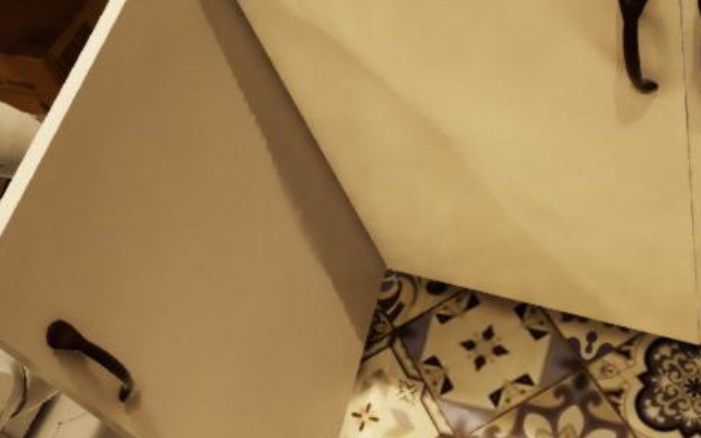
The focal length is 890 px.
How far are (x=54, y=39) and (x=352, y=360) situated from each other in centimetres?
65.7

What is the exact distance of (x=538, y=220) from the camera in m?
1.036

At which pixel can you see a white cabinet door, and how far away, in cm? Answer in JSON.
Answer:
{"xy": [202, 158], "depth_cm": 88.5}

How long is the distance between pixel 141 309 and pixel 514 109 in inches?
15.93

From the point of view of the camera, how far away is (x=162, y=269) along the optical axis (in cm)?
83.1

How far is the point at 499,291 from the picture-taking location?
124.1 cm

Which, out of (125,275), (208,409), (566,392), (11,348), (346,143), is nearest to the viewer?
(11,348)

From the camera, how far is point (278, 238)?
40.69 inches

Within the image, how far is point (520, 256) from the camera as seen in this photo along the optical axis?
1.127 metres

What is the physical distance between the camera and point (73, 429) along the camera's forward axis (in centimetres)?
114.9

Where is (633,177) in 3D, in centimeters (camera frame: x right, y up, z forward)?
(28.0, 4.1, 88.8)

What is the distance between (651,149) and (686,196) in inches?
2.93

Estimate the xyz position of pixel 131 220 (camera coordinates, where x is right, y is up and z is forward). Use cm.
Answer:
(-19.4, -0.1, 78.6)

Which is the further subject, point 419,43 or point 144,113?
point 419,43

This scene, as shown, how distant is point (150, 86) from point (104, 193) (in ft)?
0.376

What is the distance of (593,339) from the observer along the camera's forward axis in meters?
1.261

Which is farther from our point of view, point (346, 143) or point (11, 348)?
point (346, 143)

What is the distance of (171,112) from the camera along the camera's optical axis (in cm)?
83.4
